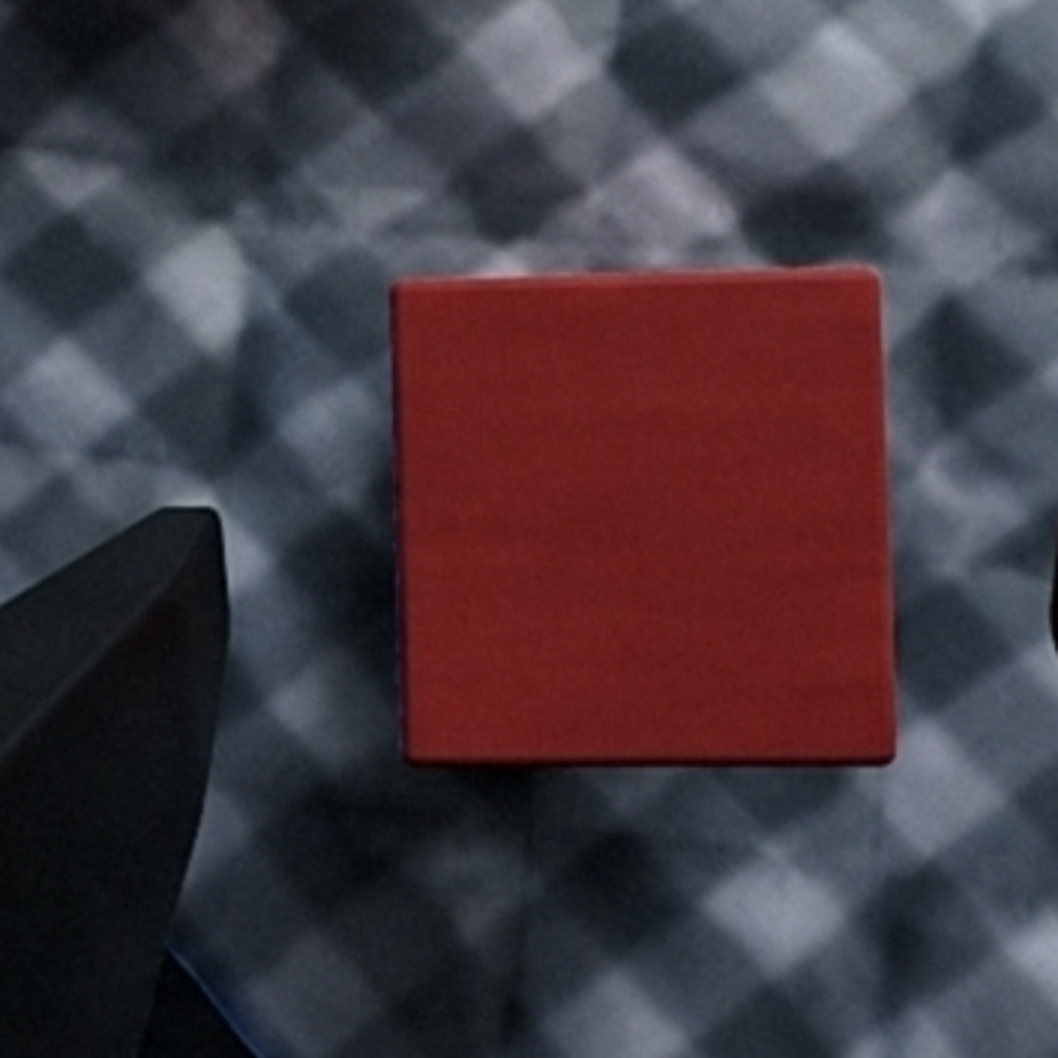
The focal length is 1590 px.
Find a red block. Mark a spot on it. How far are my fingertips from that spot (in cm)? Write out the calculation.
Where the fingertips would meet: pixel (631, 575), depth ~ 11.2 cm
Red block: pixel (672, 573), depth ~ 10.3 cm
Ahead = object depth - fingertip depth = 10.3 - 11.2 = -0.9 cm
Right of the fingertips ~ 0.1 cm
Down from the fingertips ~ -0.2 cm
Total distance = sqrt(ahead**2 + right**2 + down**2) = sqrt((-0.9)**2 + 0.1**2 + (-0.2)**2) = 0.9 cm
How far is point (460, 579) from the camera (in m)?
0.104
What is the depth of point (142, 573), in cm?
9.6
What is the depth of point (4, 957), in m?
0.074
